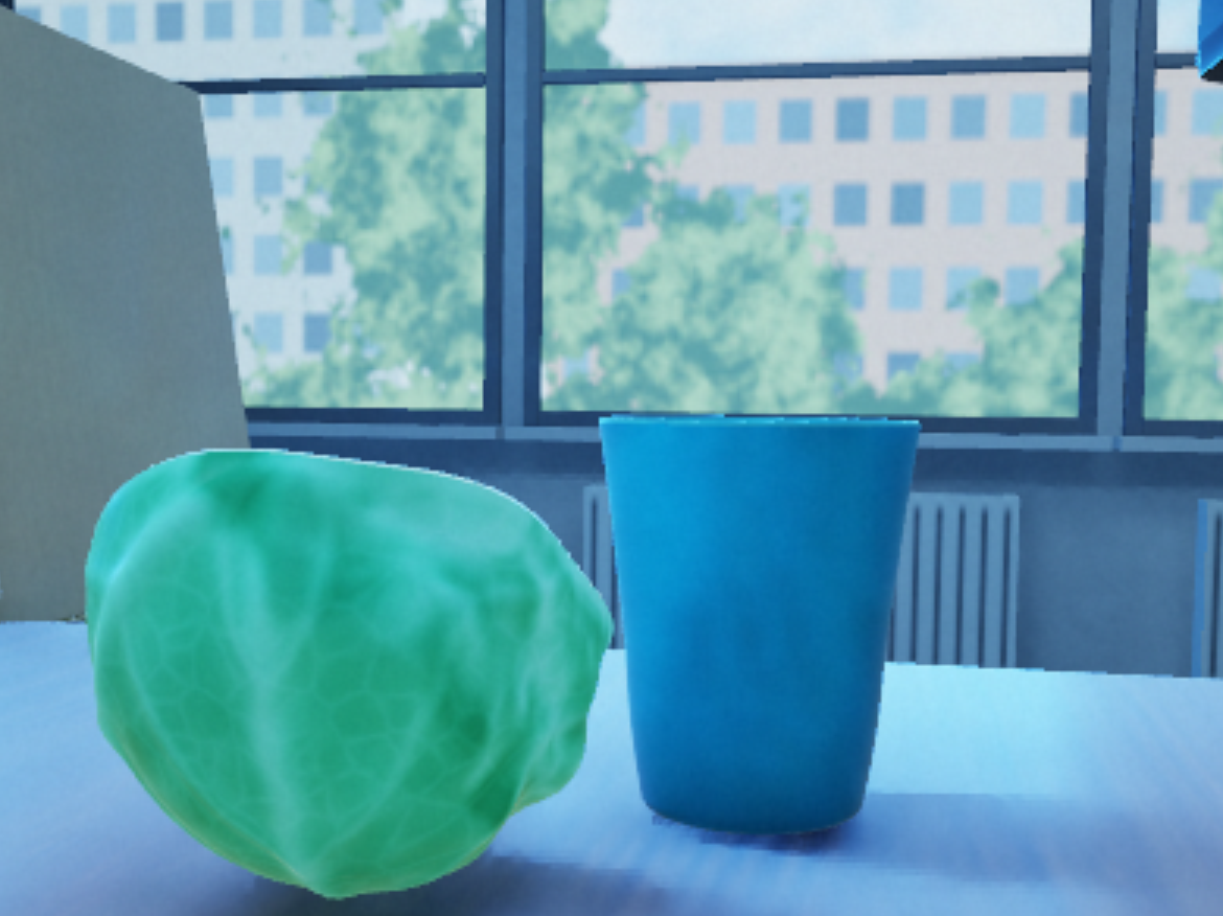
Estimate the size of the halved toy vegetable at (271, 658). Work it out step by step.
Actual size ≈ 5.2 cm
Edges: (88, 616), (585, 731)
Size in the image = sqrt((585 - 88)^2 + (731 - 616)^2) = 510 px
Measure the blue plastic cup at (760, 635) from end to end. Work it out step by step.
Actual size ≈ 5.4 cm
Edges: (760, 417), (760, 834)
Size in the image = 834 - 417 = 417 px
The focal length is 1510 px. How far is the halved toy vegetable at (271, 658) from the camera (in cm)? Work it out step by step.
Depth = focal length * actual size / size in the image = 1510 * 5.2 / 510 = 15.4 cm
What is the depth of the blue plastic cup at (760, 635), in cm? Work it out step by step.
Depth = focal length * actual size / size in the image = 1510 * 5.4 / 417 = 19.6 cm
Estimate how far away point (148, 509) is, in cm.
14.7
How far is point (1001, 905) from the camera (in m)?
0.171
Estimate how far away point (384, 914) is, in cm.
16.6
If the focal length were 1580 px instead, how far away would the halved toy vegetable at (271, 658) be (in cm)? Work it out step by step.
Depth = focal length * actual size / size in the image = 1580 * 5.2 / 510 = 16.1 cm
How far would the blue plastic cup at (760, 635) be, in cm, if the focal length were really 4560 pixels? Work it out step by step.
Depth = focal length * actual size / size in the image = 4560 * 5.4 / 417 = 59.1 cm
